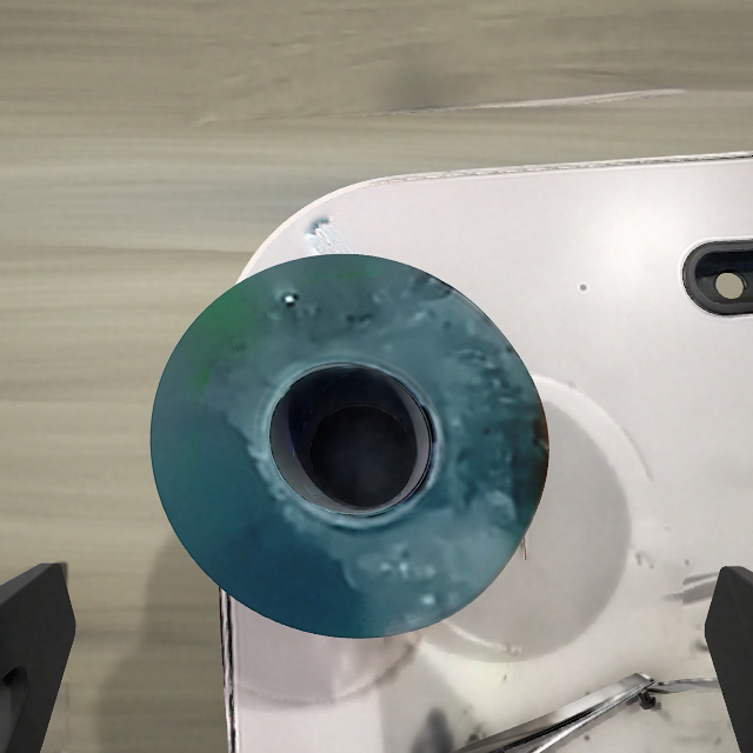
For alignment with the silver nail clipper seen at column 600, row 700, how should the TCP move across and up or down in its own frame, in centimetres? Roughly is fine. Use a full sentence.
Aligning the claw with the silver nail clipper seen at column 600, row 700 in the gripper frame takes 6 cm right and 8 cm down.
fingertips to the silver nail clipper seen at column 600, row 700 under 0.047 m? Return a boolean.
false
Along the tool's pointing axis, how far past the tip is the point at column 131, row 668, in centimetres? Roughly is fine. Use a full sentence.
Counting only the direction the gripper points, the point at column 131, row 668 is ahead of the jaw tips by 22 cm.
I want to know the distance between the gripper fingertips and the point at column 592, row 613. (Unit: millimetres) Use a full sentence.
The point at column 592, row 613 sits 116 mm from the gripper's fingertips.
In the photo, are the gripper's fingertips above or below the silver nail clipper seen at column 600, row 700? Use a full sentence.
In the photo, the gripper's fingertips are above the silver nail clipper seen at column 600, row 700.
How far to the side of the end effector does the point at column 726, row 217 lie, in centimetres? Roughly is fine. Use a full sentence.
The horizontal offset in the image from the tool tip to the point at column 726, row 217 is 11 cm right.
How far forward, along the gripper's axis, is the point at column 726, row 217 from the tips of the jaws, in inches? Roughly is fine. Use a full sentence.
The fingertips would come level with the point at column 726, row 217 after a forward move of 6 in.
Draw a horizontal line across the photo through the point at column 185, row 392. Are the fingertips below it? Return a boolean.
True.
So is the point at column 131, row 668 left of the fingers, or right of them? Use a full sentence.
To reach the point at column 131, row 668, the hand has to go left.
